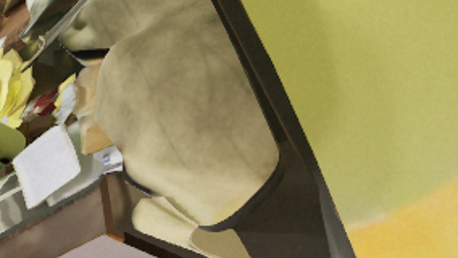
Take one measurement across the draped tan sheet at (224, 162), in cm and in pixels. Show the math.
Physical size ≈ 24.0 cm
Opposite edges: (146, 194), (277, 141)
Apparent size = √((277 − 146)² + (194 − 141)²) = 141 px
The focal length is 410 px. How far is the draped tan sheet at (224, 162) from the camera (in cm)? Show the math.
Depth = focal length × physical size / apparent size = 410 × 24.0 / 141 = 69.8 cm
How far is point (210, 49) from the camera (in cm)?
72.0
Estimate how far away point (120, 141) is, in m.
0.765
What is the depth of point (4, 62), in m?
1.094
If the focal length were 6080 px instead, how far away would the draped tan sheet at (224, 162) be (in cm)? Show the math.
Depth = focal length × physical size / apparent size = 6080 × 24.0 / 141 = 1034.9 cm
